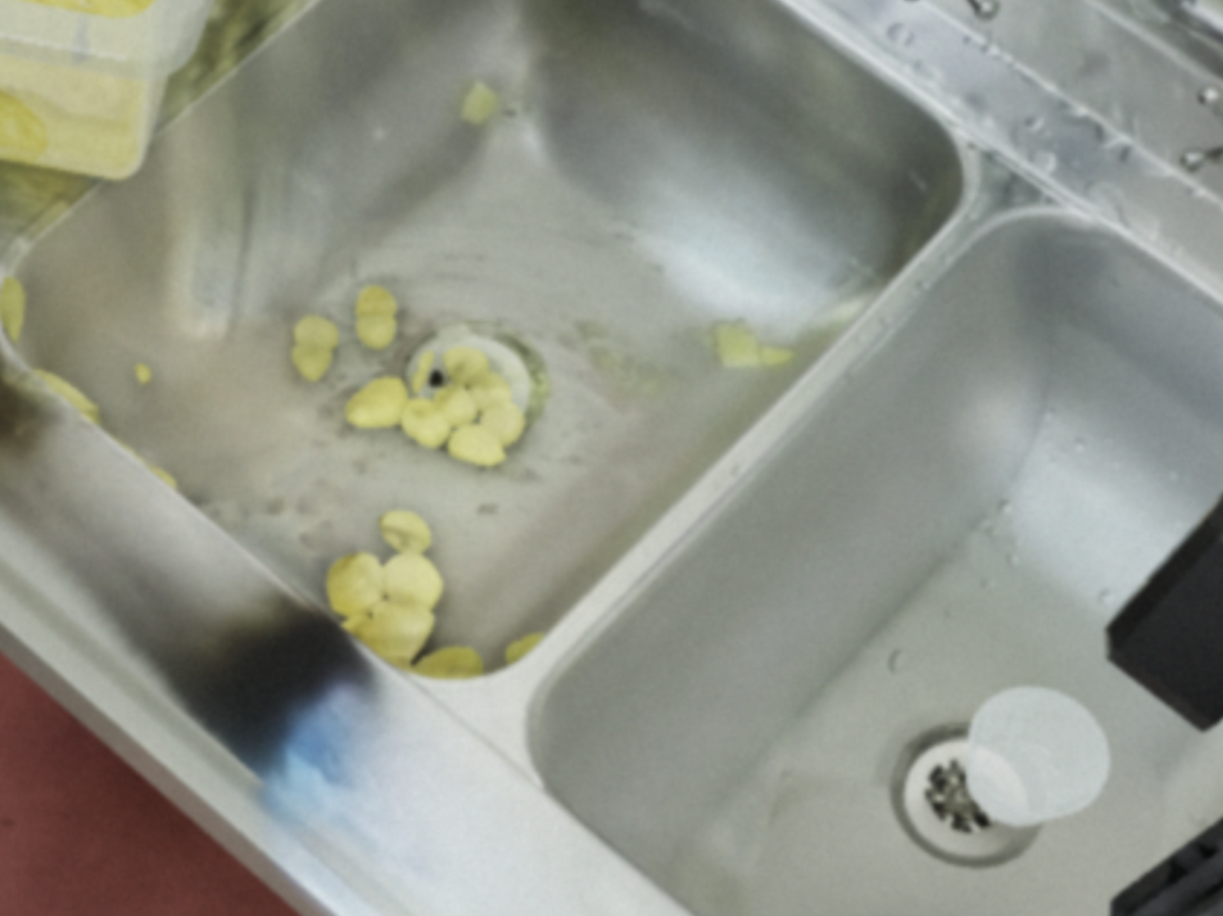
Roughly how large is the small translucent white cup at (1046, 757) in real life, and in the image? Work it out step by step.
True span ≈ 7.1 cm
Edge pixels: (966, 757), (1110, 757)
Apparent span = 1110 - 966 = 144 px
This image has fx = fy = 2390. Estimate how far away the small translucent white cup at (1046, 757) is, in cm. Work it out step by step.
Depth = focal length × true span / apparent span = 2390 × 7.1 / 144 = 117.8 cm
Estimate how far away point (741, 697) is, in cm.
121.3
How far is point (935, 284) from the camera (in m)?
1.143
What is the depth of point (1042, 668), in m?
1.228
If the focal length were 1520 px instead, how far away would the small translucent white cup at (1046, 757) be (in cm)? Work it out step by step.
Depth = focal length × true span / apparent span = 1520 × 7.1 / 144 = 74.9 cm
